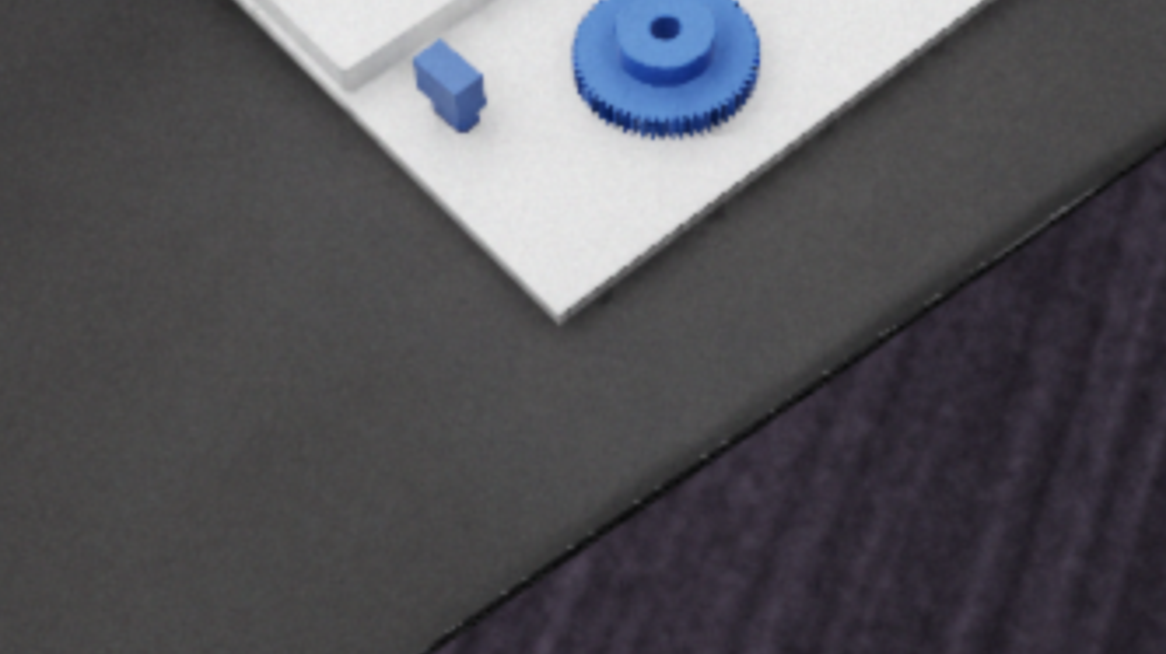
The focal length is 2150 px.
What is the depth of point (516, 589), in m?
0.612
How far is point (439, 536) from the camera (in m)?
0.623
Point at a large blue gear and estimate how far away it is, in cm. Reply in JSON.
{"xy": [646, 75], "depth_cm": 69.8}
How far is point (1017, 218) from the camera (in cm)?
68.3
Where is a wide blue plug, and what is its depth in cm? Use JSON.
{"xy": [439, 82], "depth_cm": 68.6}
